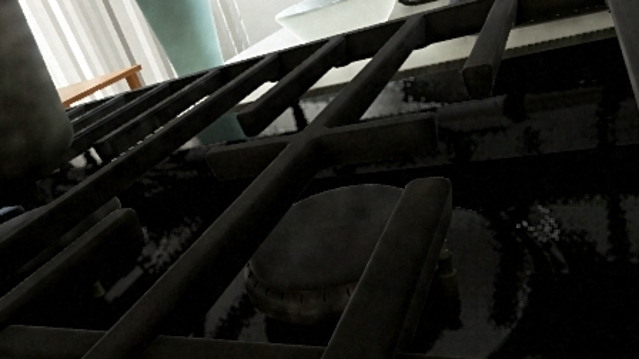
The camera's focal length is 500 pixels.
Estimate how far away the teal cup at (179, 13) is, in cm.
56.2
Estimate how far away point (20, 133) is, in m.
0.24
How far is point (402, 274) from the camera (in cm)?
8.9
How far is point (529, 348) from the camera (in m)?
0.15
